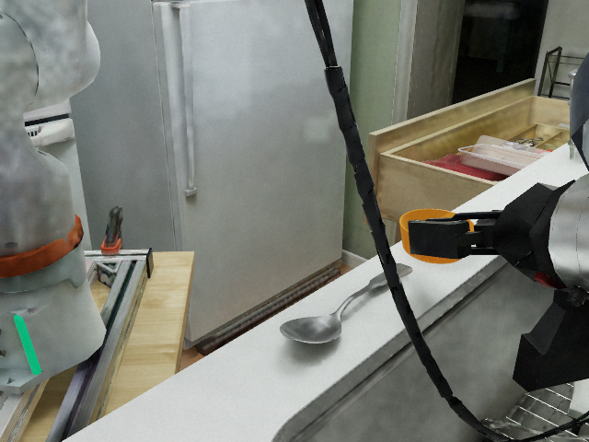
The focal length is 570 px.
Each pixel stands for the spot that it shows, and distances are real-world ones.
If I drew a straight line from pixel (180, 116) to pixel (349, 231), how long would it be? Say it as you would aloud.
One thousand sixty-eight millimetres
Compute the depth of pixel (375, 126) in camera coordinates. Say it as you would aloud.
Two thousand one hundred eight millimetres
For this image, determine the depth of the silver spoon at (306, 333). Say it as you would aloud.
Four hundred forty-four millimetres
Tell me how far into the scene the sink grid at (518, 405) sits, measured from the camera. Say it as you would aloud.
Six hundred eighty-five millimetres
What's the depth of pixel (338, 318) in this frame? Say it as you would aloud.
Four hundred fifty-nine millimetres
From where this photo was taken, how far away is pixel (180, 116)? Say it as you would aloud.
One thousand four hundred ninety-four millimetres
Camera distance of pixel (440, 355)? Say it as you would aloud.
Five hundred eighteen millimetres
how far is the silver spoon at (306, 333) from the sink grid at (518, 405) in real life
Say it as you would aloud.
Three hundred eighty millimetres
